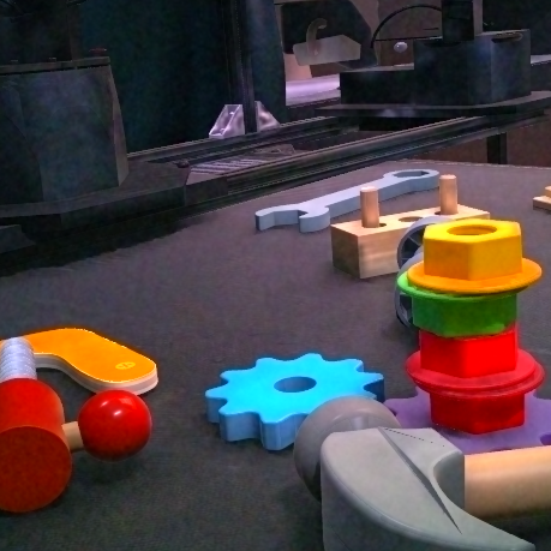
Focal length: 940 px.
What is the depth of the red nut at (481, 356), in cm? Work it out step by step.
Real span ≈ 3.3 cm
Edge pixels: (405, 363), (529, 352)
Span in pixels = √((529 - 405)² + (363 - 352)²) = 124 px
Depth = focal length · real span / span in pixels = 940 · 3.3 / 124 = 25.0 cm
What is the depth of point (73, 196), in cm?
53.3
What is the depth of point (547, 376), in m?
0.301
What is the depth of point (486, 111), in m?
0.865
